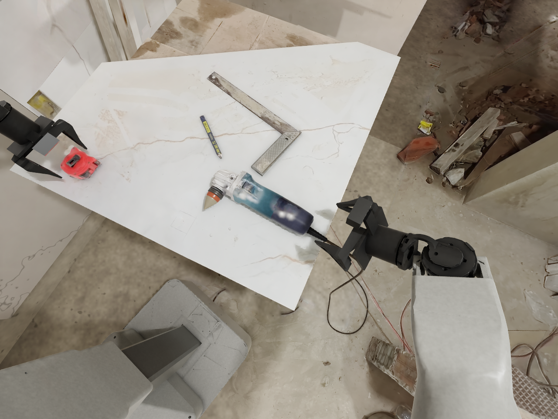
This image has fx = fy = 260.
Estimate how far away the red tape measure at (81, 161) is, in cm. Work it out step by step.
Real size ≈ 6.7 cm
Edges: (73, 176), (86, 153)
Apparent size = √((86 - 73)² + (176 - 153)²) = 26 px
Depth = focal length × real size / apparent size = 260 × 6.7 / 26 = 67.0 cm
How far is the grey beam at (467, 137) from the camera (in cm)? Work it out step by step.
Real size ≈ 53.6 cm
Edges: (434, 171), (497, 108)
Apparent size = √((497 - 434)² + (171 - 108)²) = 89 px
Depth = focal length × real size / apparent size = 260 × 53.6 / 89 = 156.6 cm
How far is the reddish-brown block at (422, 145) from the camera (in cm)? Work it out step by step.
Real size ≈ 26.4 cm
Edges: (398, 159), (435, 138)
Apparent size = √((435 - 398)² + (159 - 138)²) = 43 px
Depth = focal length × real size / apparent size = 260 × 26.4 / 43 = 159.6 cm
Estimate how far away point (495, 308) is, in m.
0.285
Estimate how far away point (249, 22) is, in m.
0.879
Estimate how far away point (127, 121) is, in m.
0.741
